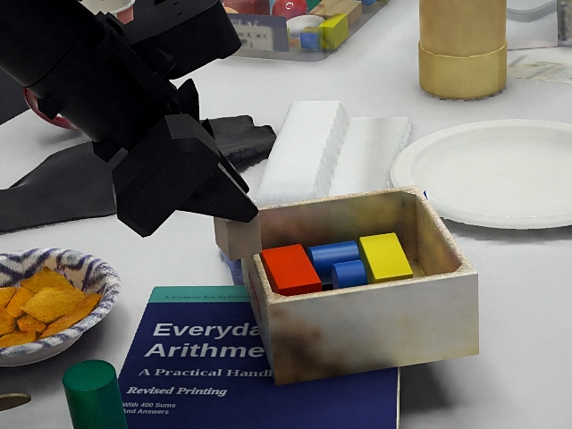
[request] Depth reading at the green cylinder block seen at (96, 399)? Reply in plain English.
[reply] Close to 65.0 cm.
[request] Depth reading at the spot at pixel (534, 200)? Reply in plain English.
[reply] Close to 101.2 cm.
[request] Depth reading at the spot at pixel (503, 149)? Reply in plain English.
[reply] Close to 110.8 cm.
